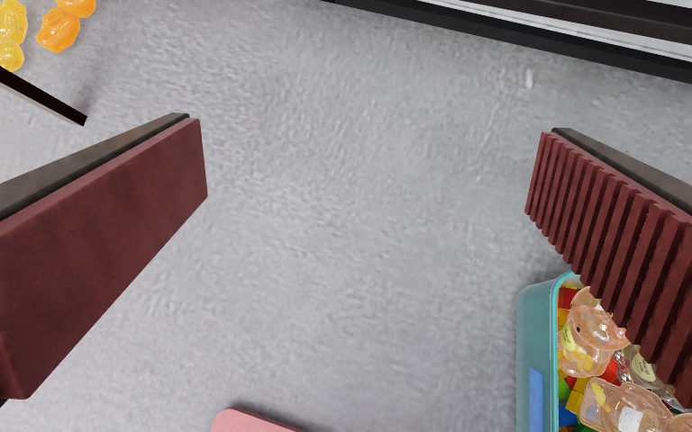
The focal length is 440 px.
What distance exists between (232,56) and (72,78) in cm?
36.6

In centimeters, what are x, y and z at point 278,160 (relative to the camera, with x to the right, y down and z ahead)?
(-13.7, -11.3, 89.6)

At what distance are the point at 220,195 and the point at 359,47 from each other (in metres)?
0.425

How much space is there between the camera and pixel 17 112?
38.44 inches

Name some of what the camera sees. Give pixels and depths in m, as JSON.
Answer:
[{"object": "orange toy", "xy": [60, 31], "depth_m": 0.938}, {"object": "teal container", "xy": [532, 332], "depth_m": 0.674}]

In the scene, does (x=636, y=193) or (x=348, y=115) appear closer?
(x=636, y=193)

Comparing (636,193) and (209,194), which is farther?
(209,194)

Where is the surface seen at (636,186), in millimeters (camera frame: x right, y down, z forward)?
(47, -5, 72)

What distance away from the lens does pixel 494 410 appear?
0.778 metres

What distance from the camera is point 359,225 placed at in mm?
858

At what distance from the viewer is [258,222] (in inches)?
34.60

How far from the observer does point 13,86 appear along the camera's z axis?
2.537 ft

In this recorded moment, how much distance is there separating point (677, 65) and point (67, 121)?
4.027ft

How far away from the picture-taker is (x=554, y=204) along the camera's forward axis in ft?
0.322

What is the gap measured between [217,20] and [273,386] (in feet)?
2.555

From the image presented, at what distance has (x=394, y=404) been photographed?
31.35 inches

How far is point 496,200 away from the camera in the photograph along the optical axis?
2.755ft

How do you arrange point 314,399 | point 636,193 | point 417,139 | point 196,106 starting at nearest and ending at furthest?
1. point 636,193
2. point 314,399
3. point 417,139
4. point 196,106
